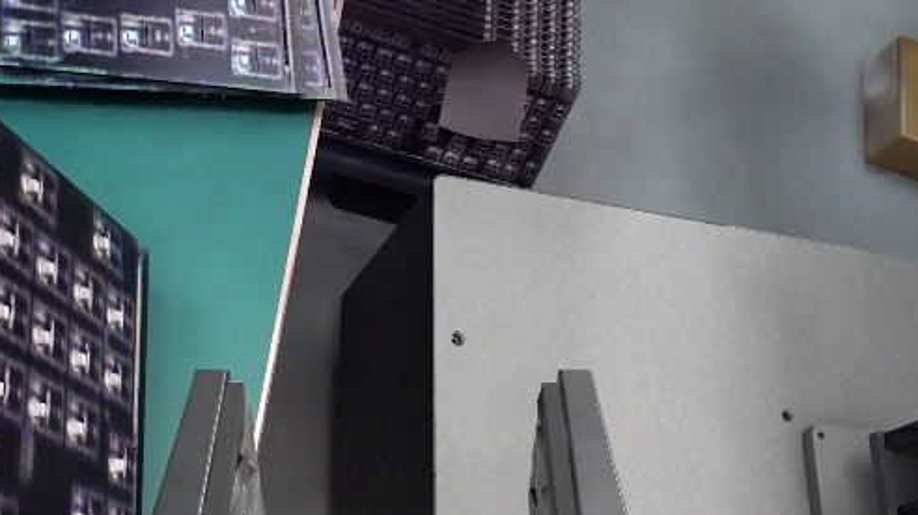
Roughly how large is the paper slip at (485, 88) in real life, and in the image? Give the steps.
True size: about 7.6 cm
Opposite edges: (446, 82), (525, 96)
Apparent size = sqrt((525 - 446)^2 + (96 - 82)^2) = 80 px
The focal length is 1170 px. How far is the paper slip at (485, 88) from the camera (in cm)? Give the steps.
Distance = focal length * true size / apparent size = 1170 * 7.6 / 80 = 111.2 cm
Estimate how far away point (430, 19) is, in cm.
105.0
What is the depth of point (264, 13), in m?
0.42
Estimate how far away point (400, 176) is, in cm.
118.7
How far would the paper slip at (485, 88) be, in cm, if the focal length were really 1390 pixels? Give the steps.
Distance = focal length * true size / apparent size = 1390 * 7.6 / 80 = 132.1 cm
